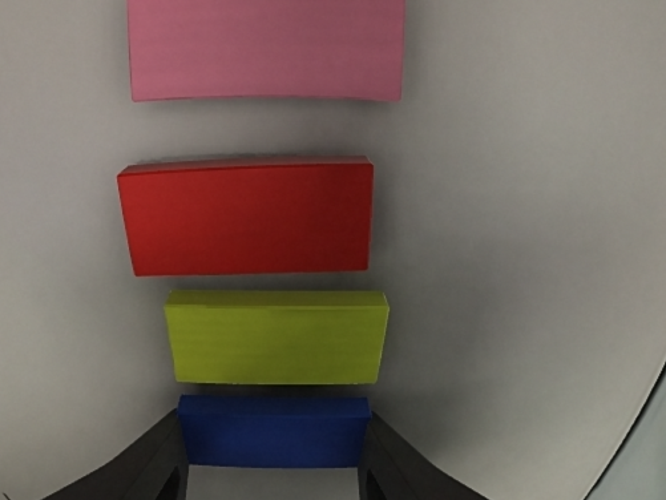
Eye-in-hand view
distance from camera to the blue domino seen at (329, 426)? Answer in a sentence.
The estimated depth of the blue domino seen at (329, 426) from the camera is 9.5 centimetres.
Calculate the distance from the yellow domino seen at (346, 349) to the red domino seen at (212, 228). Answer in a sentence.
Measured in 3D, the distance from the yellow domino seen at (346, 349) to the red domino seen at (212, 228) is 3.7 centimetres.
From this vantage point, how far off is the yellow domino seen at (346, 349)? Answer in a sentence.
As far as I can tell, the yellow domino seen at (346, 349) is 9.0 centimetres from the camera.
